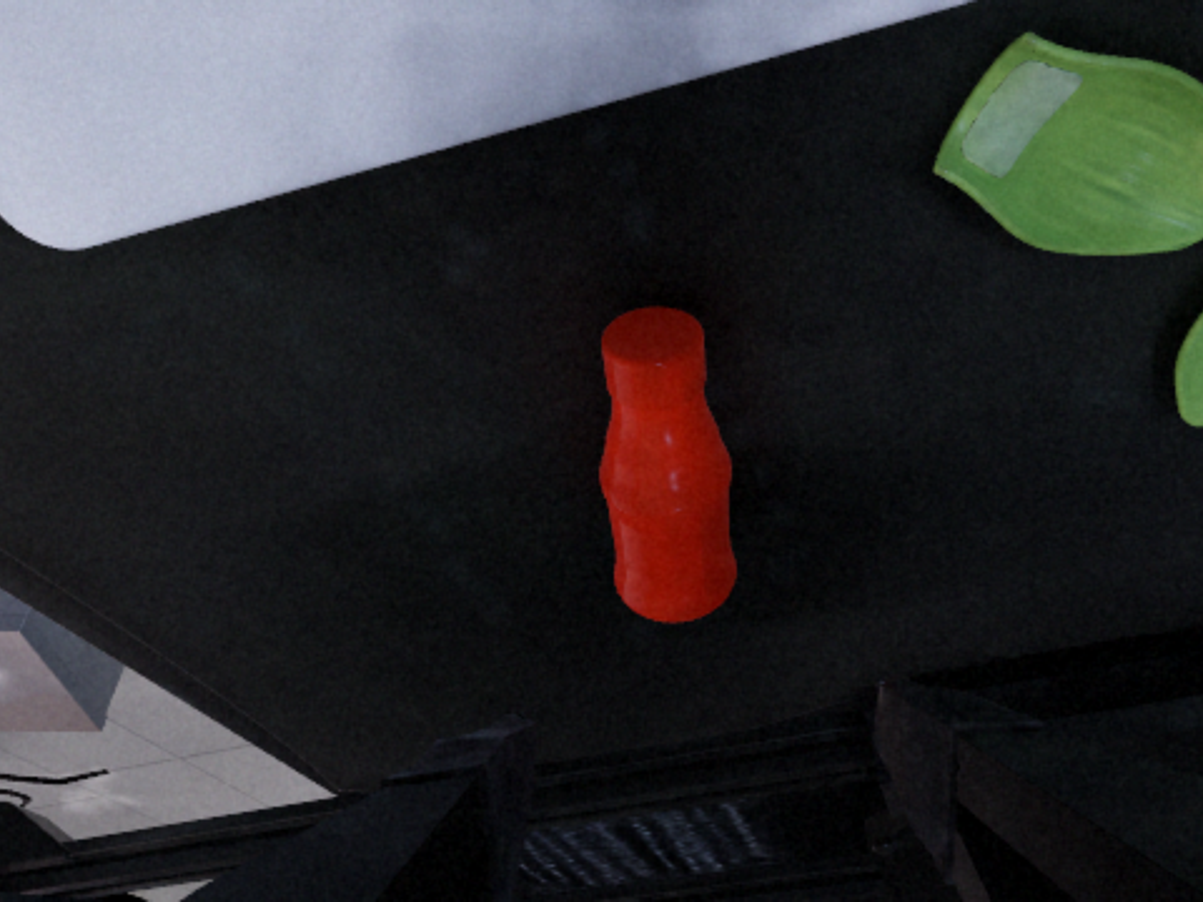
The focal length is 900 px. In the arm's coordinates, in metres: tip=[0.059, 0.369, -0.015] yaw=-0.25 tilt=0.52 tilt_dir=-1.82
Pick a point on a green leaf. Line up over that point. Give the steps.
Green leaf: at (1093, 131)
Going straight down, the gripper lands at: (684, 439)
Error right in the image ≈ 0.074 m
Error up in the image ≈ 0.051 m
Image right, in the arm's axes = (cos(yaw), sin(yaw)) = (cos(-0.25), sin(-0.25)) = (0.969, -0.247)
Image up, in the arm's axes = (-sin(yaw), cos(yaw)) = (0.247, 0.969)
Move = error right * image right + error up * image up = 0.074 * (0.969, -0.247) + 0.051 * (0.247, 0.969) = (0.084, 0.031) m
New position = tip + move = (0.059, 0.369) + (0.084, 0.031) = (0.143, 0.400) m
Length of the move = sqrt(0.084^2 + 0.031^2) = 0.090 m
Lined up before the move (within 0.02 m)? 0.090 >= 0.02, so no
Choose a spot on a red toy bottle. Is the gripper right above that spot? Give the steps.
Red toy bottle: at (687, 572)
Going straight down, the gripper lands at: (684, 439)
Error right in the image ≈ 0.000 m
Error up in the image ≈ -0.036 m
Image right, in the arm's axes = (cos(yaw), sin(yaw)) = (cos(-0.25), sin(-0.25)) = (0.969, -0.247)
Image up, in the arm's axes = (-sin(yaw), cos(yaw)) = (0.247, 0.969)
Move = error right * image right + error up * image up = 0.000 * (0.969, -0.247) + (-0.036) * (0.247, 0.969) = (-0.009, -0.035) m
New position = tip + move = (0.059, 0.369) + (-0.009, -0.035) = (0.050, 0.334) m
Length of the move = sqrt((-0.009)^2 + (-0.035)^2) = 0.036 m
Lined up (within 0.02 m)? 0.036 >= 0.02, so no
